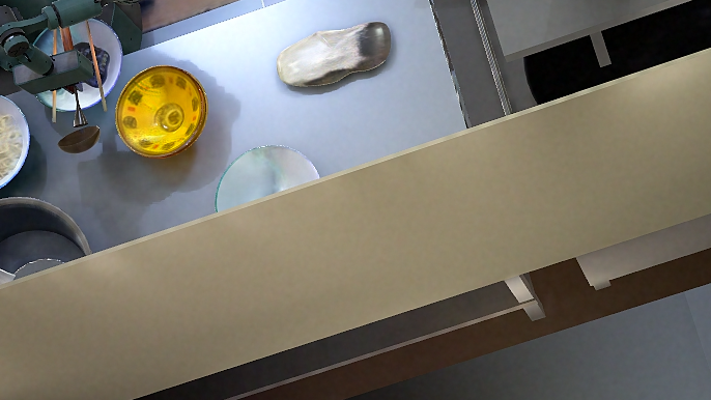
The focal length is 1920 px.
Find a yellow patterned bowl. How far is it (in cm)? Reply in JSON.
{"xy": [163, 103], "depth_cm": 429.9}
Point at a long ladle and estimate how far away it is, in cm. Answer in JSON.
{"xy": [77, 142], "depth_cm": 424.5}
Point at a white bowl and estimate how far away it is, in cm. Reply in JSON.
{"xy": [12, 109], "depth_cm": 433.6}
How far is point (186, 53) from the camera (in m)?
4.36
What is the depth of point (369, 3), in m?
4.29
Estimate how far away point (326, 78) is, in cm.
423.2
